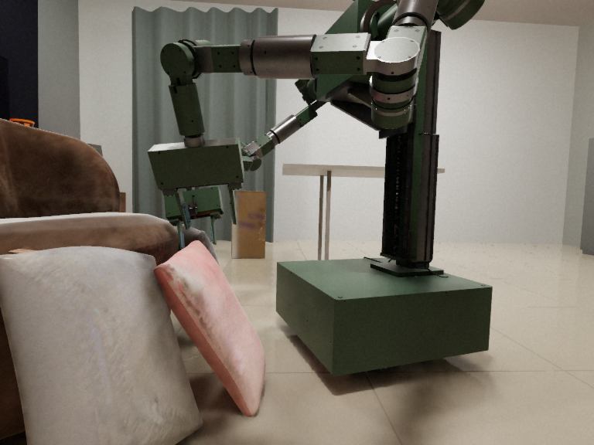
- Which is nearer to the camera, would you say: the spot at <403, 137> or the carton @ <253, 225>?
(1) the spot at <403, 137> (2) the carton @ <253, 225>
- (1)
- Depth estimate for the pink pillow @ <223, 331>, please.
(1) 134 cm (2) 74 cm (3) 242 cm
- (2)
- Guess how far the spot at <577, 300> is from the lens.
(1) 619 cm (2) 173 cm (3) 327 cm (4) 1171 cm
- (2)
